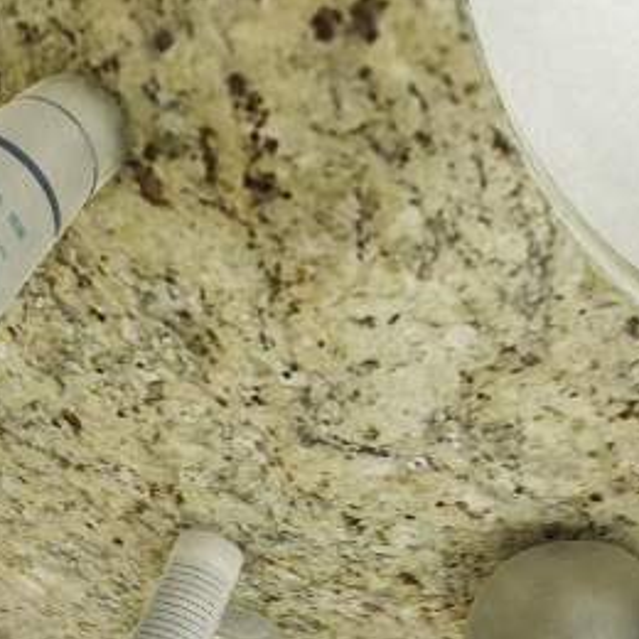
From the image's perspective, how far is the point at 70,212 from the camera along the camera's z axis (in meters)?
0.179

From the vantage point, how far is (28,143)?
0.166 metres

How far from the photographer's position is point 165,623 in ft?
0.934

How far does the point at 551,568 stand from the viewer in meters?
0.253

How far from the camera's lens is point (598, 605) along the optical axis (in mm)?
234

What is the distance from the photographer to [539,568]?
0.842ft

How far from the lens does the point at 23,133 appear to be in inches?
6.55

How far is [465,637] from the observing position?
266 mm
